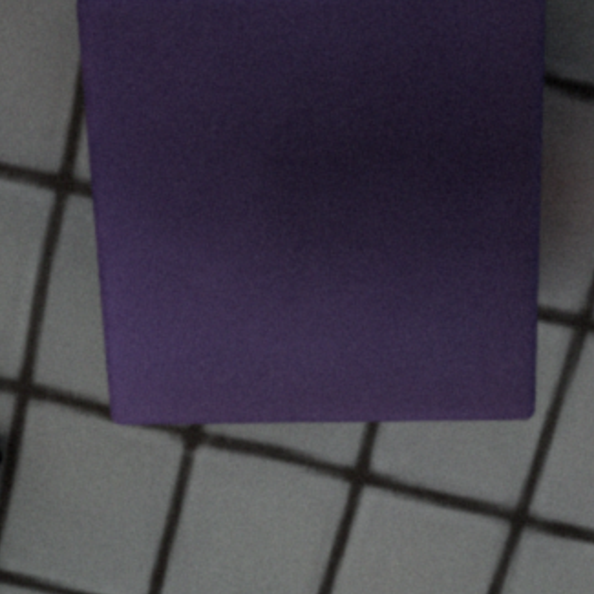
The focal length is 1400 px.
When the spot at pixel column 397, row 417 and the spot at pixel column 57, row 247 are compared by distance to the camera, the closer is the spot at pixel column 397, row 417.
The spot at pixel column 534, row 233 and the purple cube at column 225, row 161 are 0.050 m apart.
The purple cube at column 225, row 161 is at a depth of 0.220 m.
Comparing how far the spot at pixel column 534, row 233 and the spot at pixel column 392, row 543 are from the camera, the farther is the spot at pixel column 392, row 543.
